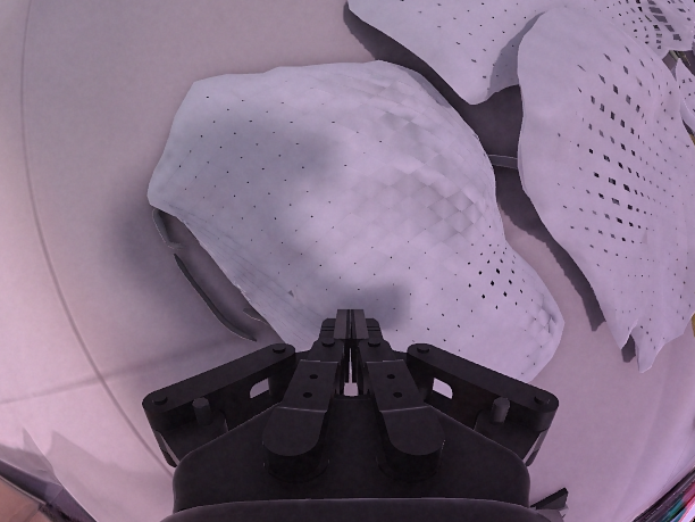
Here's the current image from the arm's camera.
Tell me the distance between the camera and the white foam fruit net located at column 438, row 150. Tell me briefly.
That's 0.141 metres.

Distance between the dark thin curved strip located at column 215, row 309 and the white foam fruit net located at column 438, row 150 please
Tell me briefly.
My estimate is 0.163 metres.

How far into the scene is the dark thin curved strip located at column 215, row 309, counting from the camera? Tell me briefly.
It's about 0.181 metres away.

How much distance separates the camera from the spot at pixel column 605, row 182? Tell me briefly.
The depth is 0.137 metres.

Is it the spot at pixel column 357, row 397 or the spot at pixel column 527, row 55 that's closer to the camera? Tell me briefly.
The spot at pixel column 357, row 397, it seems.

